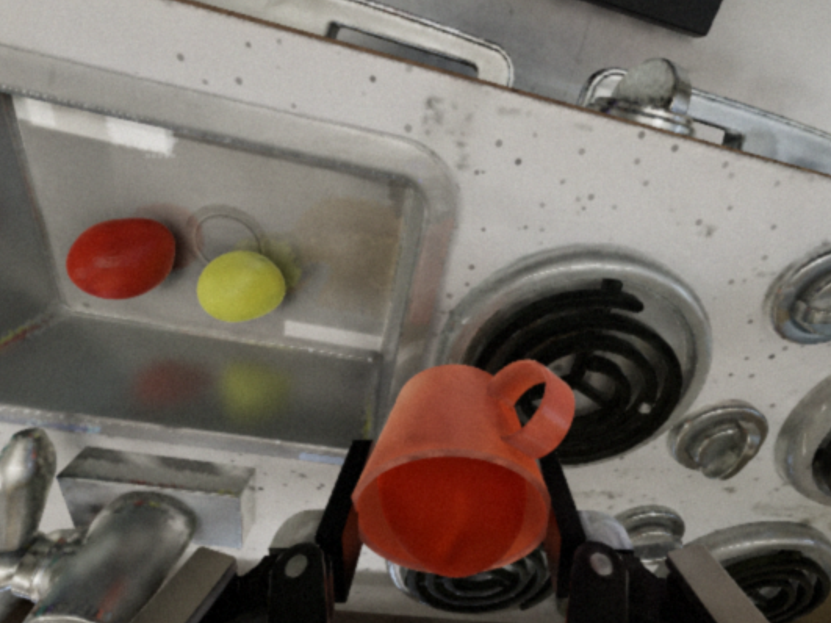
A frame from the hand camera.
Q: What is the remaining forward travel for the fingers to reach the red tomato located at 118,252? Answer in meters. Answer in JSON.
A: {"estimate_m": 0.076}
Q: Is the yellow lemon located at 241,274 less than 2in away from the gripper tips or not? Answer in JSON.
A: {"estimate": false}
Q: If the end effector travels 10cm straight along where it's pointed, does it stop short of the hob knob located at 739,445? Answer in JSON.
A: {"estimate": false}
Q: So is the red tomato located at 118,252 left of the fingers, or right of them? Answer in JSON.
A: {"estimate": "left"}
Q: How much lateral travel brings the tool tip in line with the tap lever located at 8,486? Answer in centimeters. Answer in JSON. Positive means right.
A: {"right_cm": -19.9}
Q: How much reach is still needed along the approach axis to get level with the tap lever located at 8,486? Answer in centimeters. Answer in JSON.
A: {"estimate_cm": 2.1}
